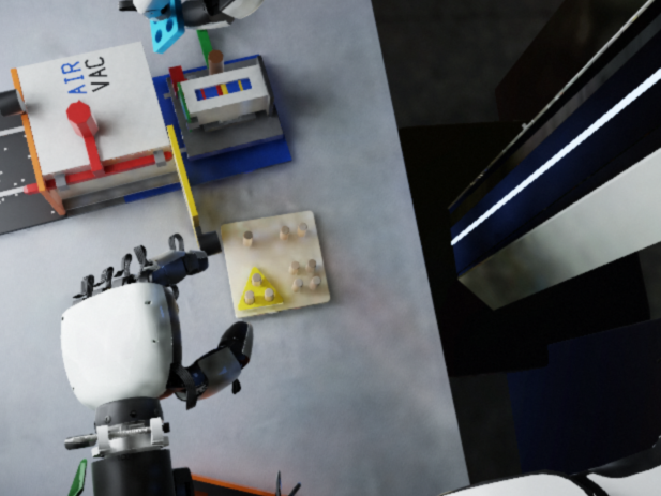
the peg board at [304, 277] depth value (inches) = 32.6
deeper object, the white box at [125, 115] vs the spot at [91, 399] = white box at [125, 115]
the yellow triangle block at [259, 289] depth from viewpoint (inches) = 31.9
